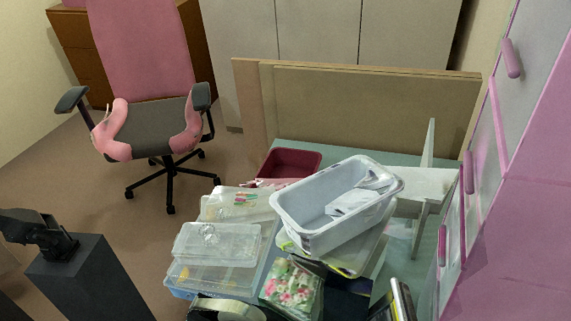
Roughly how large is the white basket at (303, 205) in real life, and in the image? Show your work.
True span ≈ 20.9 cm
Opposite edges: (286, 230), (390, 171)
Span in pixels = √((390 - 286)² + (230 - 171)²) = 120 px
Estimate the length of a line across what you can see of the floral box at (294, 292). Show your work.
True span ≈ 9.3 cm
Opposite edges: (282, 315), (307, 272)
Span in pixels = √((307 - 282)² + (315 - 272)²) = 50 px
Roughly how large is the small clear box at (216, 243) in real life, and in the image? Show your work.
True span ≈ 17.6 cm
Opposite edges: (173, 243), (260, 245)
Span in pixels = √((260 - 173)² + (245 - 243)²) = 87 px
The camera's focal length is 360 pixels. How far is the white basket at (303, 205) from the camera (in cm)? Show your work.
Distance = focal length · true span / span in pixels = 360 · 20.9 / 120 = 62.7 cm
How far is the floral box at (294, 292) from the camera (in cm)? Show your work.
Distance = focal length · true span / span in pixels = 360 · 9.3 / 50 = 67.0 cm
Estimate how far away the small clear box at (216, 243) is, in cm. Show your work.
Distance = focal length · true span / span in pixels = 360 · 17.6 / 87 = 72.8 cm
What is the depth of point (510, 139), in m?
0.307
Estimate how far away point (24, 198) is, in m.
2.276
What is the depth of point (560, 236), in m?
0.322
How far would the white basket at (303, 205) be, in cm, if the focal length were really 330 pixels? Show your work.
Distance = focal length · true span / span in pixels = 330 · 20.9 / 120 = 57.5 cm
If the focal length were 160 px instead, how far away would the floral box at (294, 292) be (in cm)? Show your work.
Distance = focal length · true span / span in pixels = 160 · 9.3 / 50 = 29.8 cm
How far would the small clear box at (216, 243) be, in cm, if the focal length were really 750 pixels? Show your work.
Distance = focal length · true span / span in pixels = 750 · 17.6 / 87 = 151.7 cm
